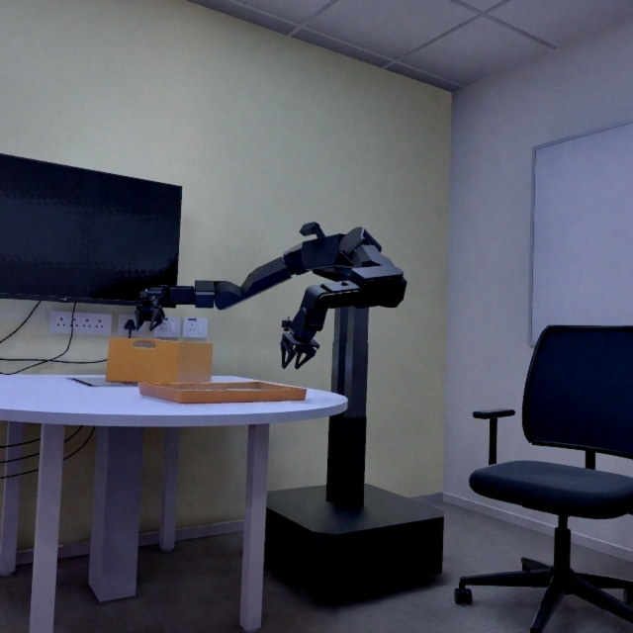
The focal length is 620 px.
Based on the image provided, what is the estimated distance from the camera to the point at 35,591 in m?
1.557

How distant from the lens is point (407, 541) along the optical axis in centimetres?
220.5

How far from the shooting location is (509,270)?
10.722 ft

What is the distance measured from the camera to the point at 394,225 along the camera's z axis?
342.8 cm

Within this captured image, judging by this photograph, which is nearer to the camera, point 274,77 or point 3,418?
point 3,418

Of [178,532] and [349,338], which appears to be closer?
[349,338]

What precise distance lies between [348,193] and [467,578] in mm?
1952

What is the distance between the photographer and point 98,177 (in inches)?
95.67

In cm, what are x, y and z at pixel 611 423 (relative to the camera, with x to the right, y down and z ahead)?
(104.2, 37.9, 217.4)

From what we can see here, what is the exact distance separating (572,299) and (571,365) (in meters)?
0.722

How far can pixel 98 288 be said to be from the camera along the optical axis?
96.10 inches

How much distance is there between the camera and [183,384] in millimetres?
1808

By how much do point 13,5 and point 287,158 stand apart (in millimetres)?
1302

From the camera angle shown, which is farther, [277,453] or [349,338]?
[277,453]

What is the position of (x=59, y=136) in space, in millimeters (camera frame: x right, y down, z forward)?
(-1035, -724, 2484)

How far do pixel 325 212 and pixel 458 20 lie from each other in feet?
3.567

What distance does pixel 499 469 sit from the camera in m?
2.111

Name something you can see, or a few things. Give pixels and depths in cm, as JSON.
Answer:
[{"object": "orange box lid", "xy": [264, 394], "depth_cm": 167.4}, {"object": "office chair", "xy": [564, 360], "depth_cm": 234.1}, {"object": "multi socket plate", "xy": [99, 326], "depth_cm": 254.2}, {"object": "white socket plate", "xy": [193, 329], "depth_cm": 276.1}]
